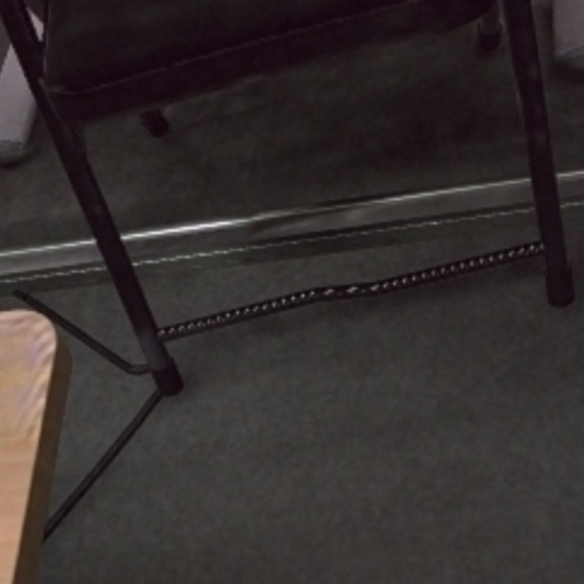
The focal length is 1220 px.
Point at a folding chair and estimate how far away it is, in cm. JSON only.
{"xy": [179, 51], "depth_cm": 97.5}
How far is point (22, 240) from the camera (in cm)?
148.7
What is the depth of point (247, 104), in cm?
154.2
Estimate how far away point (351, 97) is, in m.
1.50
